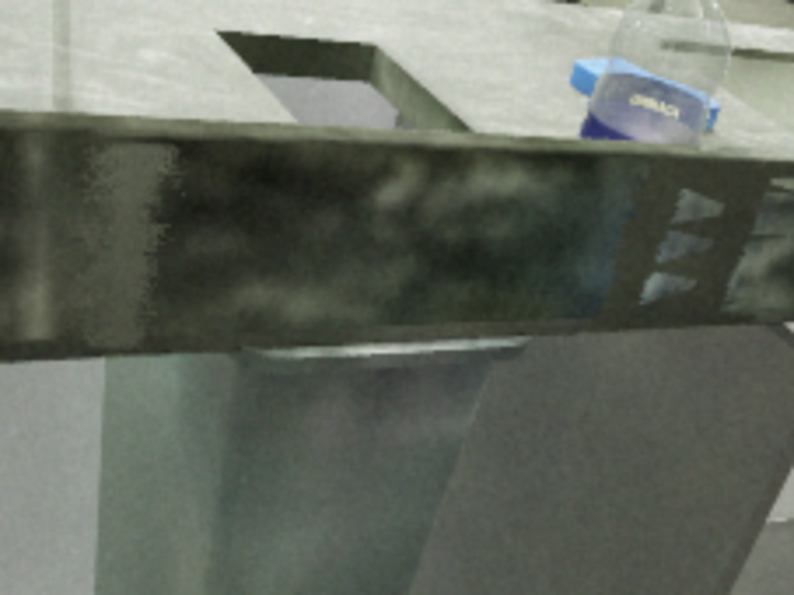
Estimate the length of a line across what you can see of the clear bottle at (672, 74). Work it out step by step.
True span ≈ 6.0 cm
Endpoints: (608, 52), (716, 90)
Span in pixels = √((716 − 608)² + (90 − 52)²) = 114 px
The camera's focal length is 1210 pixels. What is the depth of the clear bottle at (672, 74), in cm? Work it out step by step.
Depth = focal length × true span ÷ span in pixels = 1210 × 6.0 ÷ 114 = 63.7 cm
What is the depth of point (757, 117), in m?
1.06
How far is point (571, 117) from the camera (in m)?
0.94
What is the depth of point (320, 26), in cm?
97.0
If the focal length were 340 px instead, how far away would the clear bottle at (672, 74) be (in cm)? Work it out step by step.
Depth = focal length × true span ÷ span in pixels = 340 × 6.0 ÷ 114 = 17.9 cm
